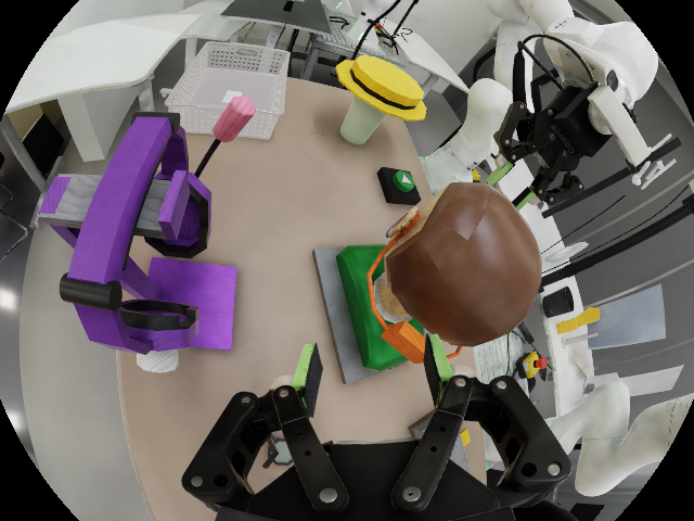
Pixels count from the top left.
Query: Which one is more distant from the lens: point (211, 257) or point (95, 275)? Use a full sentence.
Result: Of point (211, 257) and point (95, 275), the one sitting further away is point (211, 257).
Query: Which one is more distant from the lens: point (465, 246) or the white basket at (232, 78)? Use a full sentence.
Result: Of point (465, 246) and the white basket at (232, 78), the one sitting further away is the white basket at (232, 78).
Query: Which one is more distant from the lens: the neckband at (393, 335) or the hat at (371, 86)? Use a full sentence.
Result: Of the neckband at (393, 335) and the hat at (371, 86), the one sitting further away is the hat.
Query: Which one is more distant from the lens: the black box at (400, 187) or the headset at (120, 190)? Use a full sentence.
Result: Of the black box at (400, 187) and the headset at (120, 190), the one sitting further away is the black box.
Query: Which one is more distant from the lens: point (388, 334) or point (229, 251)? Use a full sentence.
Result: Of point (388, 334) and point (229, 251), the one sitting further away is point (229, 251).
